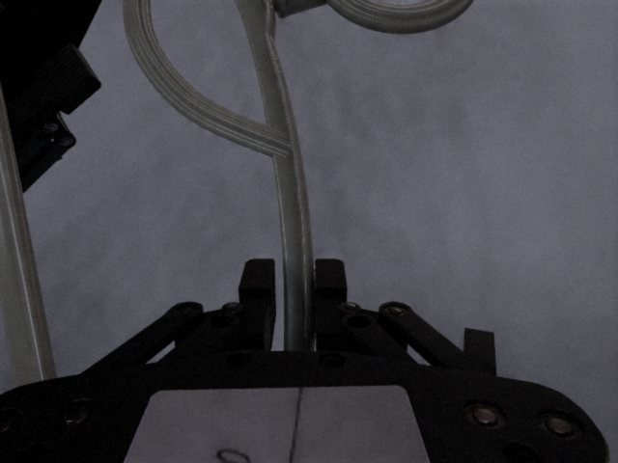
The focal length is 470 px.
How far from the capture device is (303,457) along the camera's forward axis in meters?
0.061

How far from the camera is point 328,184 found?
248 millimetres

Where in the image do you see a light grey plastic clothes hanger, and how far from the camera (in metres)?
(274, 138), 0.148 metres

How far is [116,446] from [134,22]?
0.147 metres

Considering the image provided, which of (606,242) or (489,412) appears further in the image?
(606,242)

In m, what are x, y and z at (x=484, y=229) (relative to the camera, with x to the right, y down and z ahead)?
(0.077, -0.001, 0.206)

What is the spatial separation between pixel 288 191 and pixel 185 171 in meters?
0.171

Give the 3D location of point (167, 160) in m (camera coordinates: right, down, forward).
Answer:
(-0.093, -0.047, 0.307)

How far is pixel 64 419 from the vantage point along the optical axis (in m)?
0.069

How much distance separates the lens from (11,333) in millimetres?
125

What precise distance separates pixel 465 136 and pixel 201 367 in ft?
0.609

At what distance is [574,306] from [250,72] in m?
0.226

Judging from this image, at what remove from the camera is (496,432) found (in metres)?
0.065

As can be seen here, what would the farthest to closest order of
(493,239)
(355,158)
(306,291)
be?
(355,158)
(493,239)
(306,291)

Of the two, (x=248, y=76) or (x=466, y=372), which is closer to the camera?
(x=466, y=372)

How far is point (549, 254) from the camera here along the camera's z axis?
0.192 metres

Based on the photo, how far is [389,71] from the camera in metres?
0.255

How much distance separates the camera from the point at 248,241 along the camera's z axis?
0.258m
